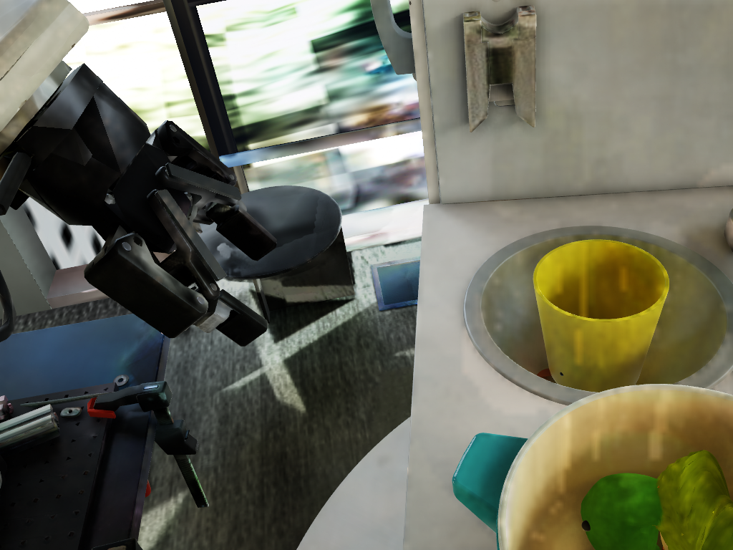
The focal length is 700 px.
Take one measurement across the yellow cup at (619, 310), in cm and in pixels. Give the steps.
Real size ≈ 7.1 cm
Opposite edges: (541, 325), (664, 302)
Apparent size = sqrt((664 - 541)^2 + (325 - 302)^2) = 125 px
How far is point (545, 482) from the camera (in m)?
0.28
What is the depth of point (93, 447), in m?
0.82
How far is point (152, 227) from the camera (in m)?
0.38
